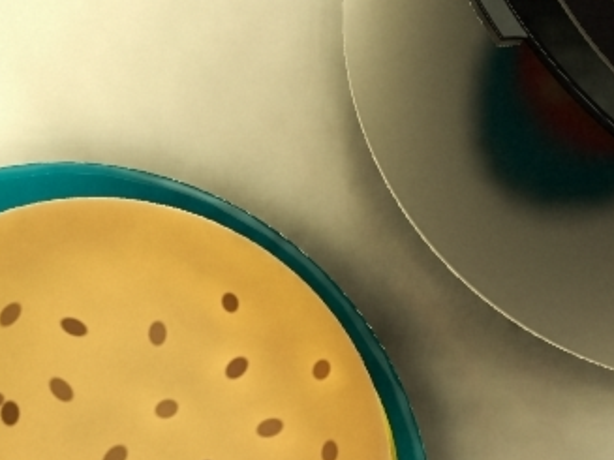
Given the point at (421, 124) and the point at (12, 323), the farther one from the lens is the point at (421, 124).
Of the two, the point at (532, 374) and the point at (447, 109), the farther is the point at (532, 374).
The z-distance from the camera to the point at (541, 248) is twenty-three centimetres.
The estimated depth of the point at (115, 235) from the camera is twenty centimetres.
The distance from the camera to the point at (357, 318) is twenty-six centimetres.
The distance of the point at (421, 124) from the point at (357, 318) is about three centimetres.
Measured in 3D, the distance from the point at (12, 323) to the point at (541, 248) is seven centimetres.
